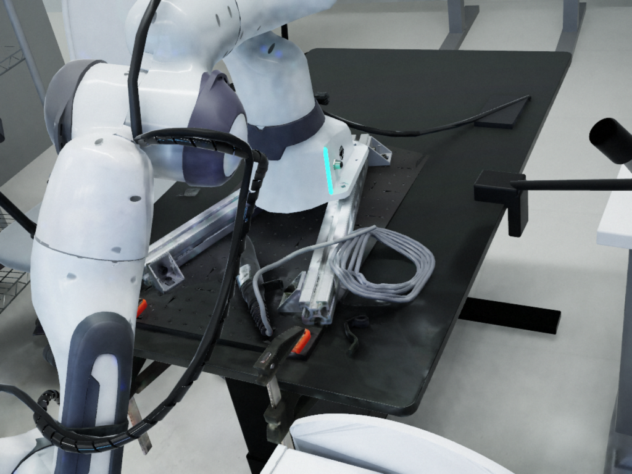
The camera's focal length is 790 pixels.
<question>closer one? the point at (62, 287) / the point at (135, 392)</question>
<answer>The point at (62, 287) is closer.</answer>
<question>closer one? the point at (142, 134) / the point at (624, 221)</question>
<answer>The point at (142, 134) is closer.</answer>
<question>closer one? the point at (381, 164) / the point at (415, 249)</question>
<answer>The point at (415, 249) is closer.</answer>
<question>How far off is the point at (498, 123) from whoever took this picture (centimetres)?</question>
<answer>The point at (498, 123) sits about 139.8 cm away.</answer>
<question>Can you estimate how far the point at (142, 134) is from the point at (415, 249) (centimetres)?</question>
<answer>51.1 cm</answer>
